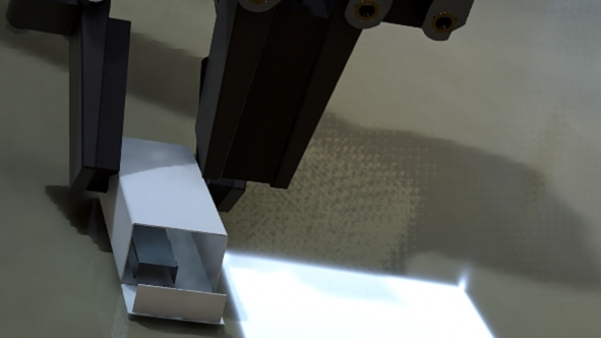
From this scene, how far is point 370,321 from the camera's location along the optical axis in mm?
519

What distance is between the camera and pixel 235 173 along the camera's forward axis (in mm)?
429

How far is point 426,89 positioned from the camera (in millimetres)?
800

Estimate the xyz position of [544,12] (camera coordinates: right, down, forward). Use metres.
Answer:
(0.154, -0.099, 1.042)

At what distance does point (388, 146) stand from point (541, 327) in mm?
169

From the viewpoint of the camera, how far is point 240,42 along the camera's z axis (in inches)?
15.81

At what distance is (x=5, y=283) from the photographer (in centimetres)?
48.3

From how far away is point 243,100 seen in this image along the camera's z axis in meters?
0.413

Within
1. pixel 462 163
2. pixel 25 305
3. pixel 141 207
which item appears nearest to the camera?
pixel 25 305

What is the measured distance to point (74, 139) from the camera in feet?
1.762

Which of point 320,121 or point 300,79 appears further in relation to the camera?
point 320,121

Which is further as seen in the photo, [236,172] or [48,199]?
[48,199]

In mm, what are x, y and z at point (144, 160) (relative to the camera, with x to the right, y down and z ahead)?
(-51, -3, 545)

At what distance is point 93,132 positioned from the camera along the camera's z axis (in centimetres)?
52.6

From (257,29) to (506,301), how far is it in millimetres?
197

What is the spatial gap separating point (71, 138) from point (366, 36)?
0.354 m

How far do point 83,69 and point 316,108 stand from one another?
0.138 meters

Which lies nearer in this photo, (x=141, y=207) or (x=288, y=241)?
(x=141, y=207)

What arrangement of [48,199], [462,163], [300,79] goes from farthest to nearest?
[462,163]
[48,199]
[300,79]

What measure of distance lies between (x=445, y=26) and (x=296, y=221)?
0.642 ft

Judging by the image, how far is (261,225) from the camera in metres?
0.575

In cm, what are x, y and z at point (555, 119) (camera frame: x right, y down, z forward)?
(12.4, -2.4, 80.2)

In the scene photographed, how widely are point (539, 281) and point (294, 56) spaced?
21.0 centimetres
